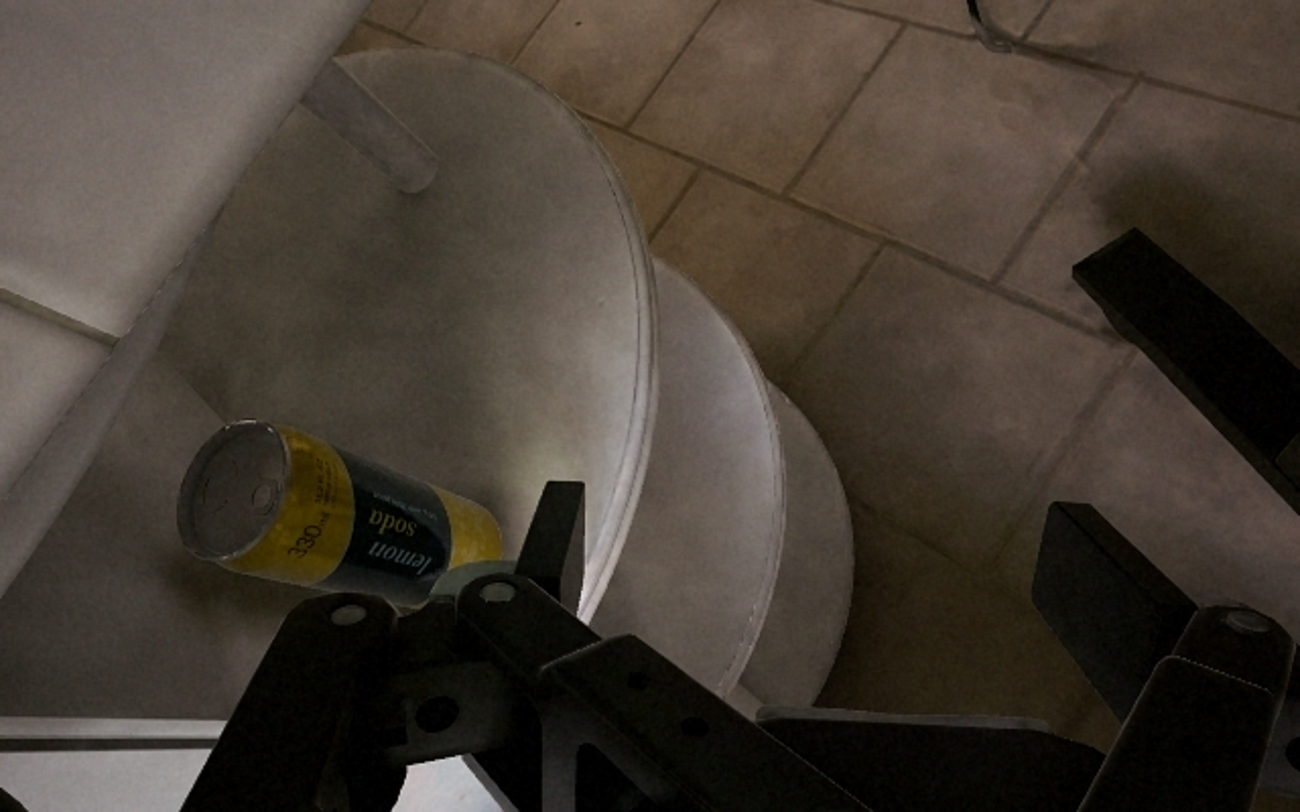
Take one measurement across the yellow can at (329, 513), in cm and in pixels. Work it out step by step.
Physical size ≈ 14.2 cm
Edges: (182, 481), (501, 552)
Apparent size = sqrt((501 - 182)^2 + (552 - 481)^2) = 327 px
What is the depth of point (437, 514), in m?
0.375
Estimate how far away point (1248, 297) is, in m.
0.884
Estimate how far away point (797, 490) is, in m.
0.935
